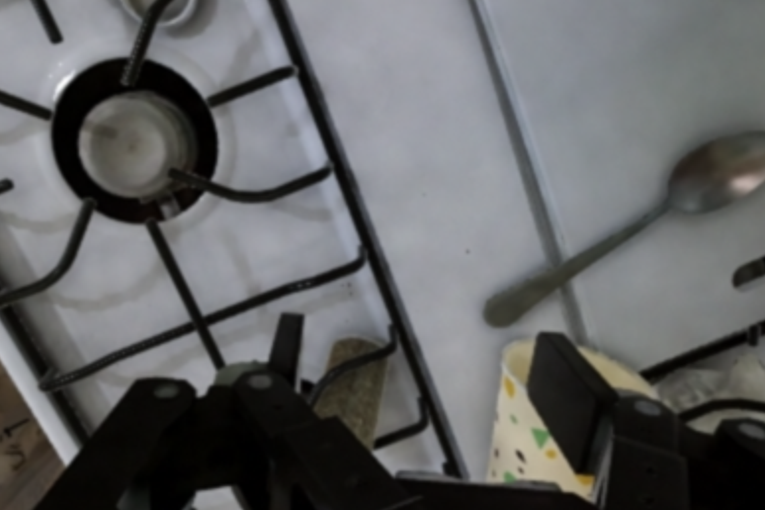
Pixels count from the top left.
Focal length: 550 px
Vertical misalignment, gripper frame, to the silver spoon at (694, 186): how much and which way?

Up 1.4 centimetres

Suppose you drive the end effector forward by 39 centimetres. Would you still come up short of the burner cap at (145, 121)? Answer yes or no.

No

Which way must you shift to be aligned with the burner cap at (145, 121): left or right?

Left

